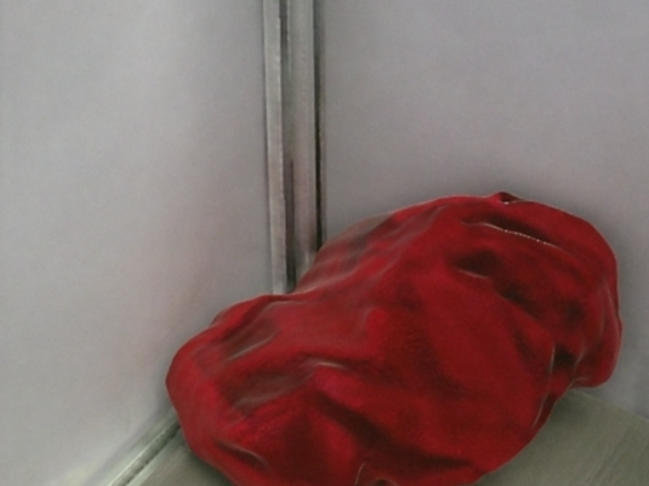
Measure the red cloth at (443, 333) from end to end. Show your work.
Real span ≈ 25.5 cm
Opposite edges: (225, 477), (600, 232)
Span in the image = √((600 − 225)² + (477 − 232)²) = 448 px
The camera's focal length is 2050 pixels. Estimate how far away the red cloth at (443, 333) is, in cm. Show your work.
Depth = focal length × real span ÷ span in the image = 2050 × 25.5 ÷ 448 = 116.7 cm
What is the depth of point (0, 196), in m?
1.048
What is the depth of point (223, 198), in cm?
126.2
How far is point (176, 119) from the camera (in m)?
1.181
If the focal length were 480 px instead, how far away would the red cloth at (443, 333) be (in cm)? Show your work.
Depth = focal length × real span ÷ span in the image = 480 × 25.5 ÷ 448 = 27.3 cm
